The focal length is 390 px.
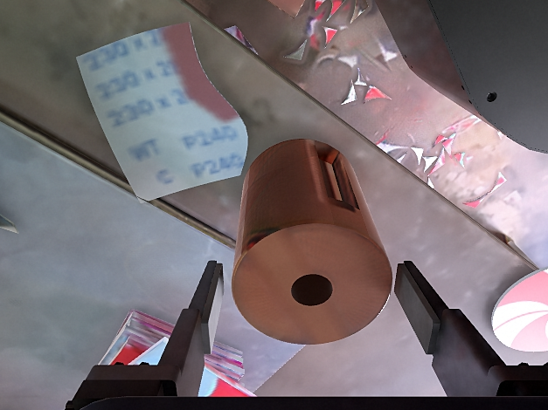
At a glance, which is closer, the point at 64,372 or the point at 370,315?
the point at 370,315

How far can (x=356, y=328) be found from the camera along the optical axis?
20.1 centimetres

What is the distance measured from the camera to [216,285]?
178 millimetres

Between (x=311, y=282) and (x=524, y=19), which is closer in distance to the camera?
(x=311, y=282)

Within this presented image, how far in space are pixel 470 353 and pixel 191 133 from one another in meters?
0.193

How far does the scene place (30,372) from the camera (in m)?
0.341

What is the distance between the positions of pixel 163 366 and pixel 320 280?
0.350ft

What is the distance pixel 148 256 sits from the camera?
279 millimetres

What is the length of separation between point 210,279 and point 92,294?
163 millimetres

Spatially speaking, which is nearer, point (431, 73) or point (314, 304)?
point (314, 304)

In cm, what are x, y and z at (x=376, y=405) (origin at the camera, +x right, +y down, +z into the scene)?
(2.7, 5.3, 10.0)

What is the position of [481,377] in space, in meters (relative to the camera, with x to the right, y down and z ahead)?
(0.067, 0.056, 0.123)

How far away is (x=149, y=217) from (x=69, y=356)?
16.8 cm

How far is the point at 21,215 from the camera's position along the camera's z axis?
0.262 metres

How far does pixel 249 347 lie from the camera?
32.6 centimetres

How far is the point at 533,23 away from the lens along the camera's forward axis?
0.458 metres

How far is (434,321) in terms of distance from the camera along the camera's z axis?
15.5 centimetres
